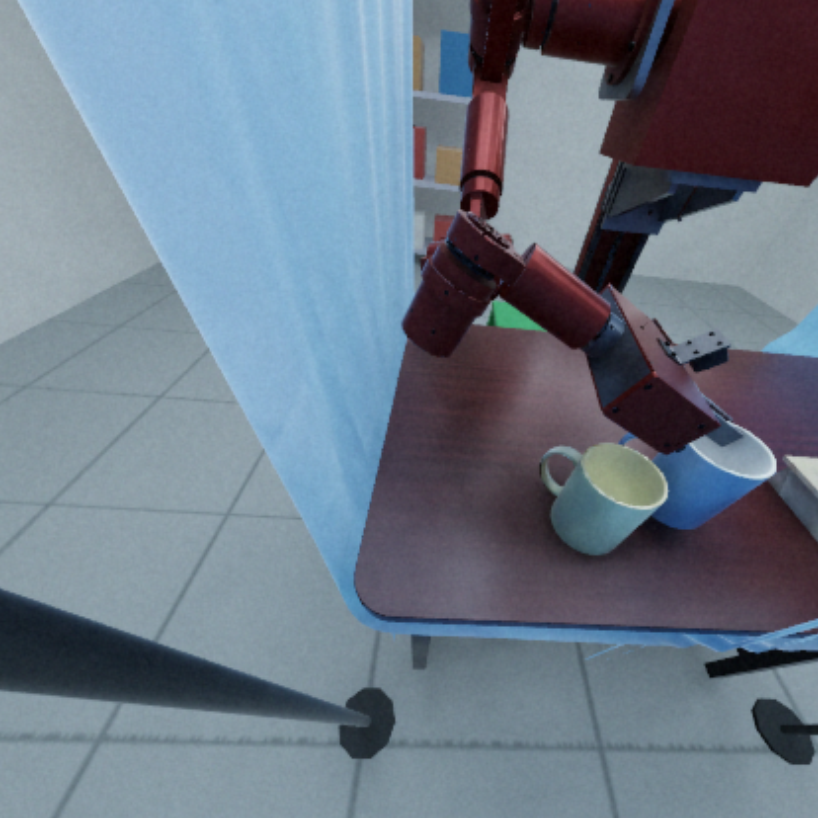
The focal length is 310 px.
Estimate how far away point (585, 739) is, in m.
0.797
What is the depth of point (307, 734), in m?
0.758
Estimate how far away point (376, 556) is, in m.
0.323
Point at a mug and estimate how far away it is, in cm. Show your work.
Location: (583, 514)
Edges: (553, 525), (634, 450)
Span in the image = √((634 - 553)² + (525 - 450)²) = 110 px
True span ≈ 11.8 cm
Depth = focal length × true span / span in the image = 310 × 11.8 / 110 = 33.3 cm
